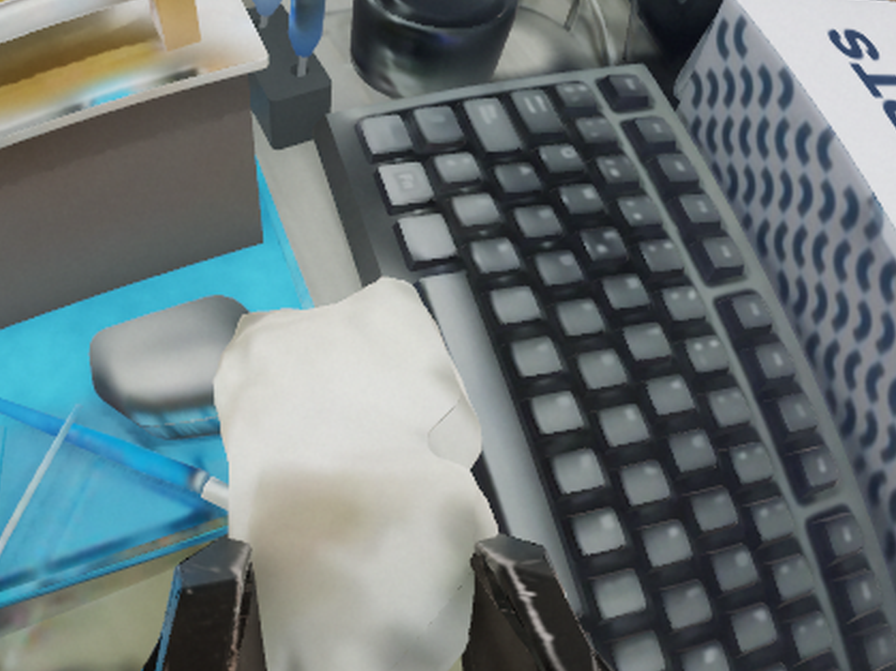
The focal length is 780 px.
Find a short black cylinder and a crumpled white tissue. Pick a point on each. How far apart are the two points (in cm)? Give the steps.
Short black cylinder: pixel (456, 11), depth ≈ 26.5 cm
Crumpled white tissue: pixel (294, 402), depth ≈ 9.6 cm
Gap in the image plane ≈ 16.6 cm
Depth gap = 26.5 - 9.6 = 16.9 cm
Total distance = sqrt(gap in the image plane^2 + depth gap^2) = sqrt(16.6^2 + 16.9^2) = 23.7 cm
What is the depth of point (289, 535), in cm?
8.8
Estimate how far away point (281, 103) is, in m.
0.264
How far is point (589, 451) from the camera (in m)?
0.229
